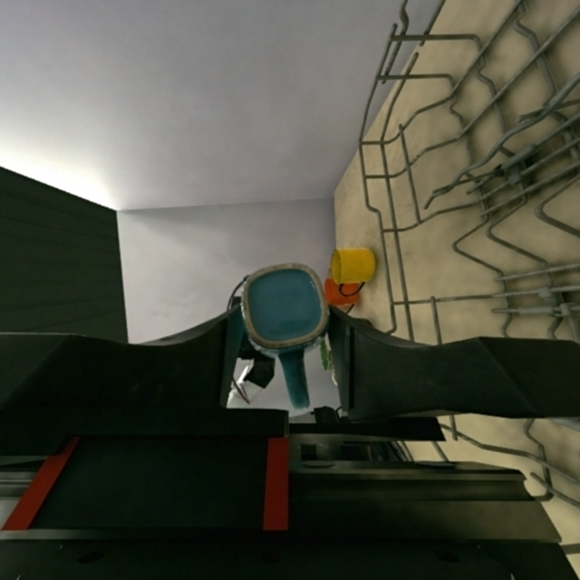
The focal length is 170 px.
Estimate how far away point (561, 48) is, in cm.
13.0
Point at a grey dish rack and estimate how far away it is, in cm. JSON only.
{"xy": [517, 159], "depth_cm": 14.7}
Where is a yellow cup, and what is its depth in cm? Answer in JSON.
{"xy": [363, 262], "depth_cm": 39.9}
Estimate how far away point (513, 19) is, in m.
0.15
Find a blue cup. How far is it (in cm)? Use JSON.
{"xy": [269, 293], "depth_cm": 10.6}
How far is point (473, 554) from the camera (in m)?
0.02
